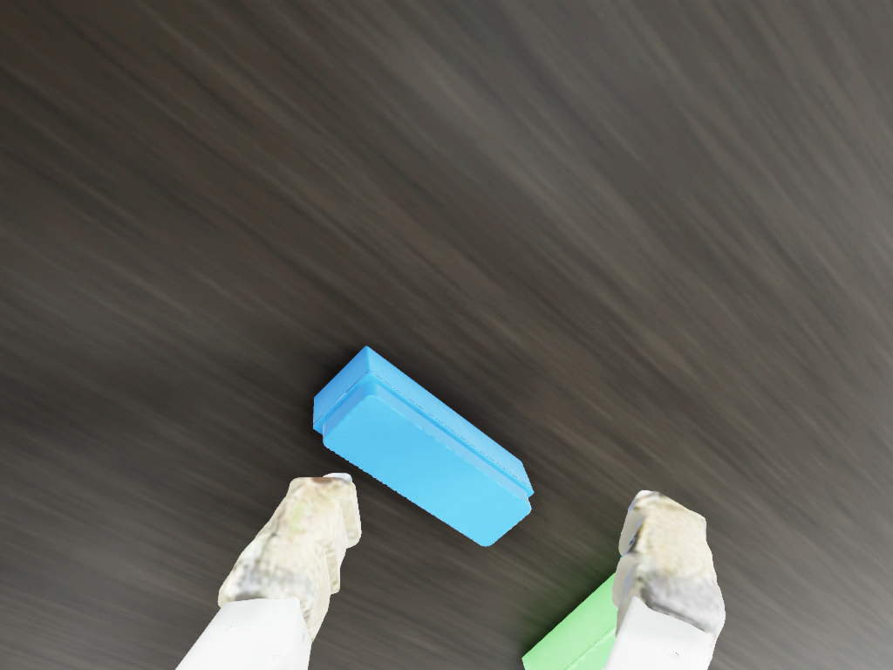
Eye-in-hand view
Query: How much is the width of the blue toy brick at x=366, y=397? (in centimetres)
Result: 2.5 cm.
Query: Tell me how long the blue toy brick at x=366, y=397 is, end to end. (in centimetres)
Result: 5.8 cm.
